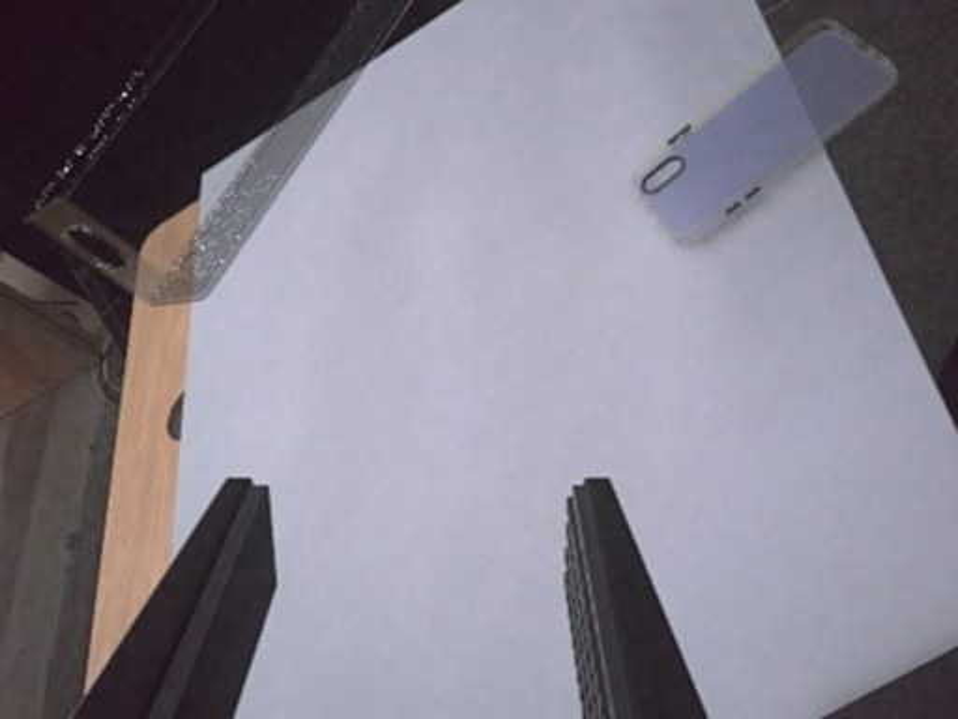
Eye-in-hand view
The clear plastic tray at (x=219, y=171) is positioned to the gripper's left.
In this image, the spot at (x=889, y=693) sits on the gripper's right.
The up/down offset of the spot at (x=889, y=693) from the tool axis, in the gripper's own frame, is 0.176 m down.
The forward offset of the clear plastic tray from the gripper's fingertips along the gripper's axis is 0.297 m.
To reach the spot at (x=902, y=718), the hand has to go right.
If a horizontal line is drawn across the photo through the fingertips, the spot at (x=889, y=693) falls below it.
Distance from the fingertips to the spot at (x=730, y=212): 0.428 m.
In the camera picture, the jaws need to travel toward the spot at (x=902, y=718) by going down.
